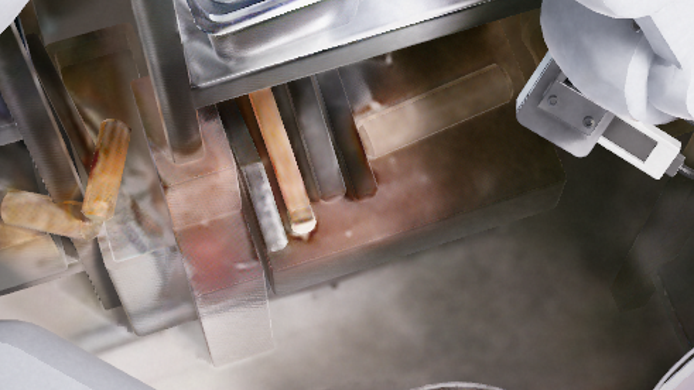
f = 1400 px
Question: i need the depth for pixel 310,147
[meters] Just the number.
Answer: 1.52

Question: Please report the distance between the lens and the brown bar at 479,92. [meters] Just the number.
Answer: 1.54

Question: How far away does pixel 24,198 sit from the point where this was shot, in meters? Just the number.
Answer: 1.47

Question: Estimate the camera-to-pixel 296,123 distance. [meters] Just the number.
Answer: 1.57

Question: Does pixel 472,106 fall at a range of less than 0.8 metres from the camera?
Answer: no

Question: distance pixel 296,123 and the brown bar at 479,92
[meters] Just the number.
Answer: 0.21

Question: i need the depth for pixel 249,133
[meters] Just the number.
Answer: 1.56

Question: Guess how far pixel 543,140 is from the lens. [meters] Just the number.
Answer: 1.56

